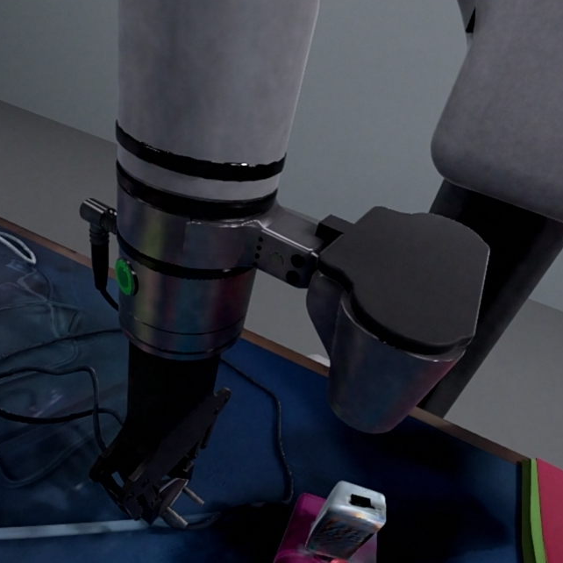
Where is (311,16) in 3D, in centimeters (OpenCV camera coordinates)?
(0.8, -7.3, 11.5)

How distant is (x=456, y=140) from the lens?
0.36m

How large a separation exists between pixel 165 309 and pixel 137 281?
14 mm

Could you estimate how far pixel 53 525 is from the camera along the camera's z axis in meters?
0.27

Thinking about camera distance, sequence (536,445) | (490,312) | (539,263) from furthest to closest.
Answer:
(536,445) > (490,312) > (539,263)

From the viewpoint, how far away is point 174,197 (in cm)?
12.5

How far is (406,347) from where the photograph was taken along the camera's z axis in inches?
3.76

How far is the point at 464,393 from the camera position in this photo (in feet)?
5.43

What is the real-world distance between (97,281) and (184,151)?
10.8cm

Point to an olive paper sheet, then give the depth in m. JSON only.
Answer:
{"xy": [530, 555], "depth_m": 0.344}

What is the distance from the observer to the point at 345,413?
0.12 m

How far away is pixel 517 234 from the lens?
52.4cm

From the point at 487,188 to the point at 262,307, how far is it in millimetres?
1501

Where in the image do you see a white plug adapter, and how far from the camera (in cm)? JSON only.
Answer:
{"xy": [348, 516], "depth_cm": 24.8}

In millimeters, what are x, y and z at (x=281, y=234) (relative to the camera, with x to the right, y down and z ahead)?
(0, -16, 136)

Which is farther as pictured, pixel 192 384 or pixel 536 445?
pixel 536 445

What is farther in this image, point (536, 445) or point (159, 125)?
point (536, 445)

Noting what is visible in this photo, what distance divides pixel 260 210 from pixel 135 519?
192mm

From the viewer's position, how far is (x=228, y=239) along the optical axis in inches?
5.28
